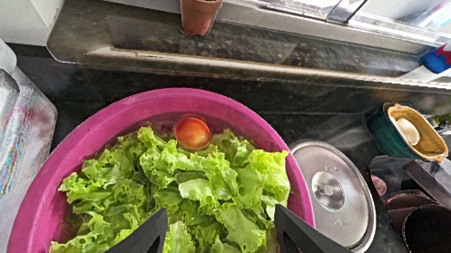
The real width of the orange red tomato located at (195,138) is roughly 4.9 cm.
The estimated depth of the dark brown pot located at (441,229) from the camera is 36.9 cm.
Comparing the orange red tomato located at (195,138) with the green lettuce leaves, the nearer to the camera is the green lettuce leaves.
As the crow flies, the orange red tomato located at (195,138) to the dark brown pot located at (441,229) is 57.5 cm.
